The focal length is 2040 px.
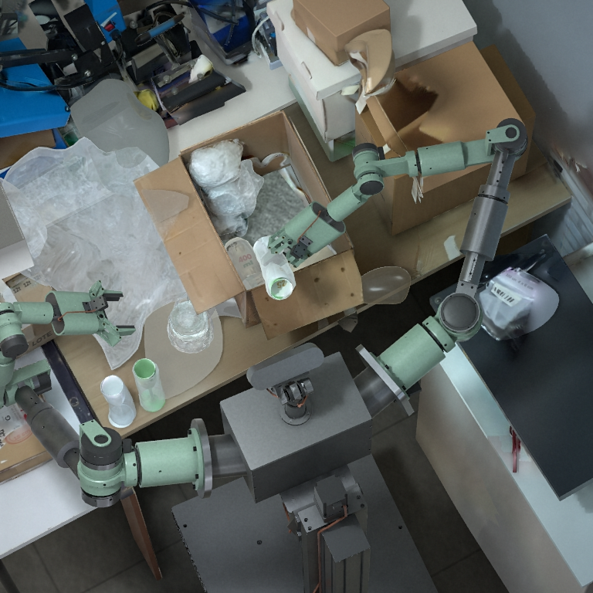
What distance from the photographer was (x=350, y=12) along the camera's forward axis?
15.195 ft

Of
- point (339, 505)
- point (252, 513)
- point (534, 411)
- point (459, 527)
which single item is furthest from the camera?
point (459, 527)

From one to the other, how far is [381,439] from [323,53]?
1346mm

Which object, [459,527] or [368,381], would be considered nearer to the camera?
[368,381]

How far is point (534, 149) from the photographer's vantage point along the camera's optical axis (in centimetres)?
508.1

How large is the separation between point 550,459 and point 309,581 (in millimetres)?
612

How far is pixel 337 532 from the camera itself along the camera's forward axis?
4.248 metres

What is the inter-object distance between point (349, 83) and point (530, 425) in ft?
2.924

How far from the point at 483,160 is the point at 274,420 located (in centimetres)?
72.6

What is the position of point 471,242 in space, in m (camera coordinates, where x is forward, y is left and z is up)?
(4.254, -0.365, 0.114)

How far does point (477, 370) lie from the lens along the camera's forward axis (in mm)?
4694

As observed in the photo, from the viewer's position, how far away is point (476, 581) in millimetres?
5502

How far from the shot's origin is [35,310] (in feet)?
13.963

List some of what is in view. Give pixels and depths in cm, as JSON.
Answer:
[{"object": "tan curved packaging", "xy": [371, 69], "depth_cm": 460.1}, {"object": "tall translucent cup", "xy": [274, 264], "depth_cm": 447.0}, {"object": "labelled clear bag", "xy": [534, 303], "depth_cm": 473.6}, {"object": "open brown cardboard box", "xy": [316, 297], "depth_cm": 470.1}]

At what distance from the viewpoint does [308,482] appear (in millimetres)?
4361

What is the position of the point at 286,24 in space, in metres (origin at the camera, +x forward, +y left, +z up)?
(4.779, 0.023, 0.638)

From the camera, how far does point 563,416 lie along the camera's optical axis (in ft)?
15.240

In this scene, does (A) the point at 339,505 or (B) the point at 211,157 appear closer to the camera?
(A) the point at 339,505
